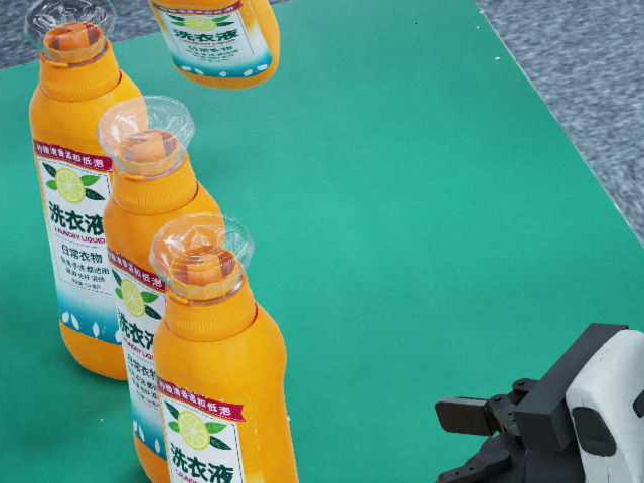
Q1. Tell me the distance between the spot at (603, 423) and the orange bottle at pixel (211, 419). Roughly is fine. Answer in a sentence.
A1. The actual distance between the spot at (603, 423) and the orange bottle at pixel (211, 419) is close to 1 foot.

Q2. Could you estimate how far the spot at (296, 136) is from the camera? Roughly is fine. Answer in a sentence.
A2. In this image, the depth of the spot at (296, 136) is roughly 8 feet.

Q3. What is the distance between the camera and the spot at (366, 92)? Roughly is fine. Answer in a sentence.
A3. The camera is separated from the spot at (366, 92) by 8 feet.

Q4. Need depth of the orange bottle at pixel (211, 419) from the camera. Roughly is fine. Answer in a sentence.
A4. The camera is separated from the orange bottle at pixel (211, 419) by 6 feet.

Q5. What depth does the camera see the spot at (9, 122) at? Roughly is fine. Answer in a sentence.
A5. The spot at (9, 122) has a depth from the camera of 8 feet.

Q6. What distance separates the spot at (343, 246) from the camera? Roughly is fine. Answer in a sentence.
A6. The camera sees the spot at (343, 246) at a depth of 7 feet.

